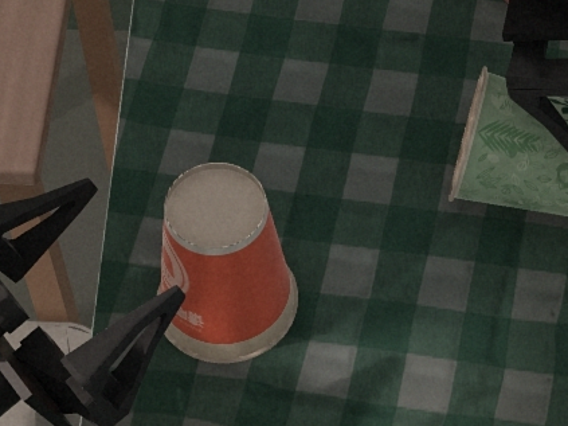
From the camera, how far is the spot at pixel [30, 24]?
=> approx. 1.45 meters
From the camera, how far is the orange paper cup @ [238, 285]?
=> approx. 0.99 meters
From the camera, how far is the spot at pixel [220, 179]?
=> approx. 0.99 meters
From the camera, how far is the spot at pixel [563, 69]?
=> approx. 0.95 meters
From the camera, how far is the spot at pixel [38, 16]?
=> approx. 1.45 meters
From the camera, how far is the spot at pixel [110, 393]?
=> approx. 0.93 meters
